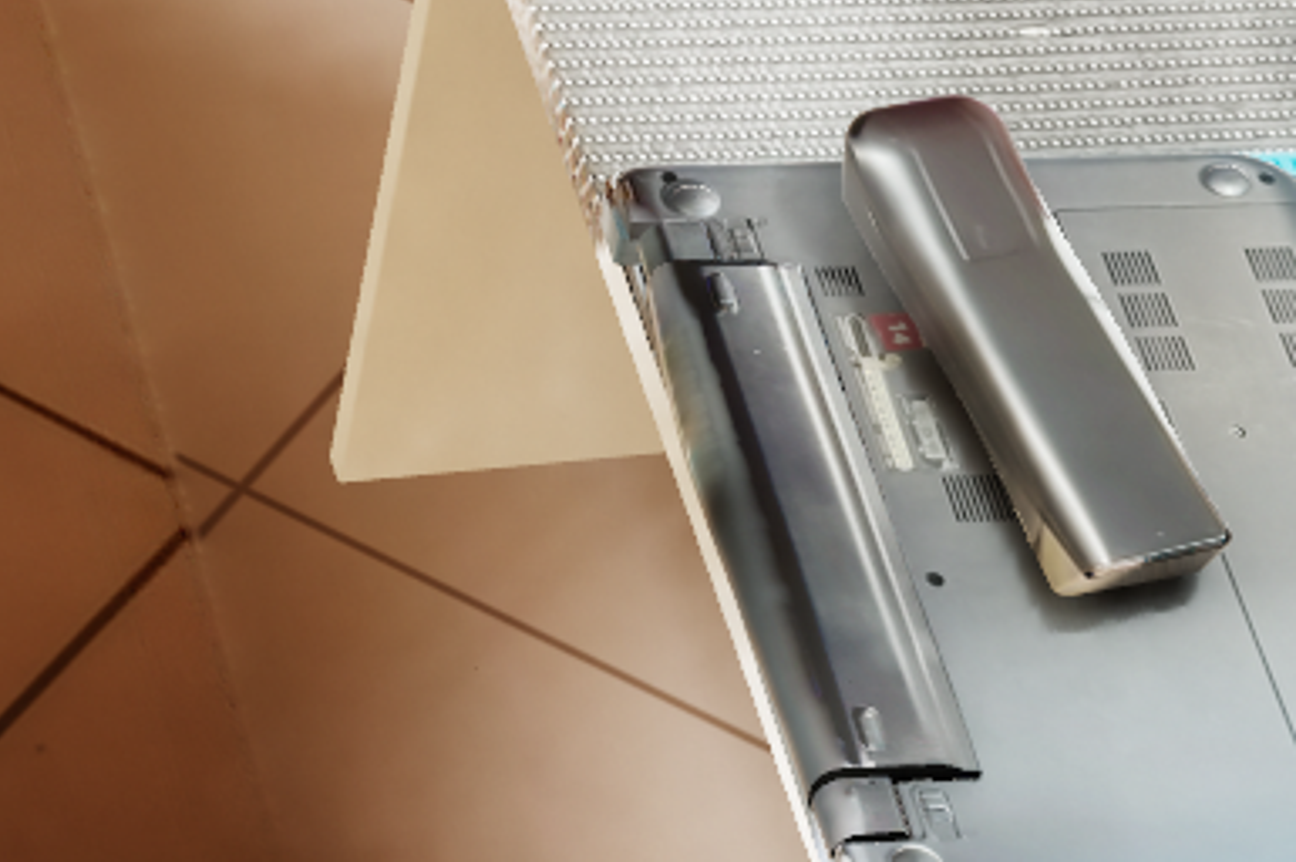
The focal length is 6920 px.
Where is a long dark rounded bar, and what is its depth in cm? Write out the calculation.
Location: (984, 247)
Edges: (953, 385), (1103, 301)
Span in the image = sqrt((1103 - 953)^2 + (385 - 301)^2) = 172 px
Actual span: about 5.5 cm
Depth = focal length * actual span / span in the image = 6920 * 5.5 / 172 = 221.3 cm
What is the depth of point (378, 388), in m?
3.165
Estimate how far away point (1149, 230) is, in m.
2.256
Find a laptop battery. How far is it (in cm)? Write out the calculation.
Location: (725, 318)
Edges: (717, 556), (881, 496)
Span in the image = sqrt((881 - 717)^2 + (556 - 496)^2) = 175 px
Actual span: about 5.7 cm
Depth = focal length * actual span / span in the image = 6920 * 5.7 / 175 = 225.4 cm
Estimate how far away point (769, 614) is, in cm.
209.1
